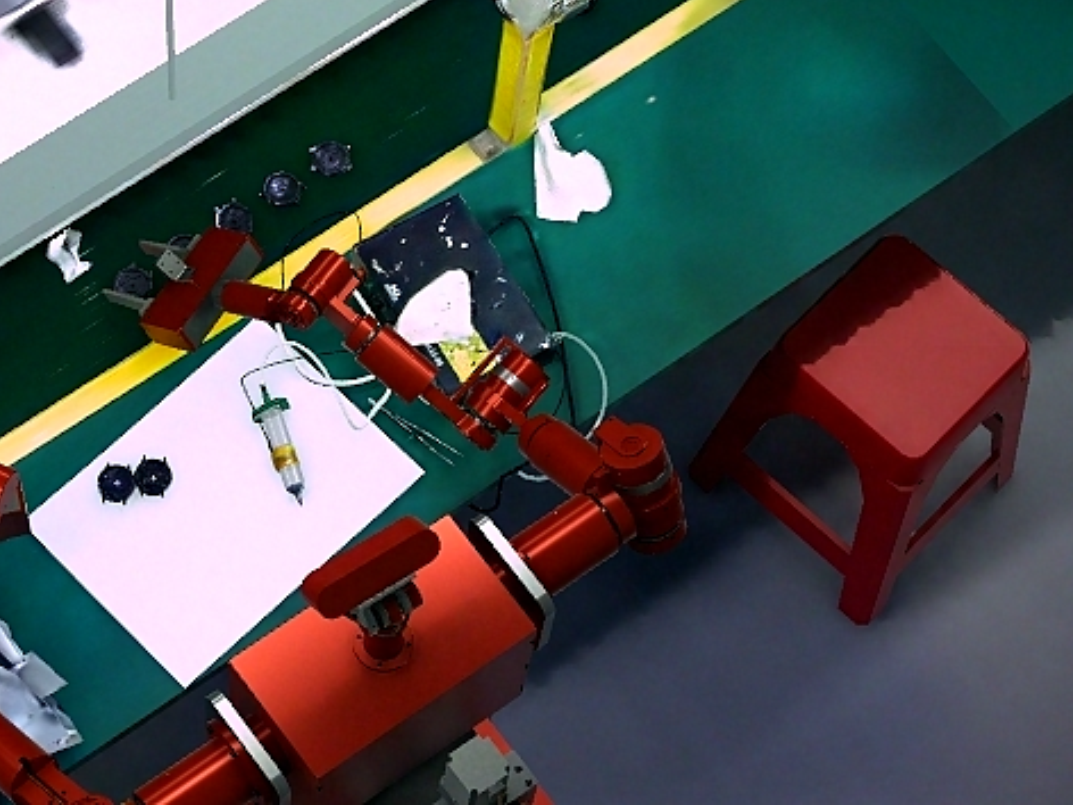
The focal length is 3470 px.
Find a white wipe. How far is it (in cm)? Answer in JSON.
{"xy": [451, 321], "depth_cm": 444.9}
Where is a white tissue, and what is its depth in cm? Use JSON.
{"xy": [576, 187], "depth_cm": 459.5}
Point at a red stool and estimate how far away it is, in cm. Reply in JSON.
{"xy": [878, 358], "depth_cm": 483.1}
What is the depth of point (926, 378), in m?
4.821
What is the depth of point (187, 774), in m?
3.844
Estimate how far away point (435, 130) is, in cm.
464.4
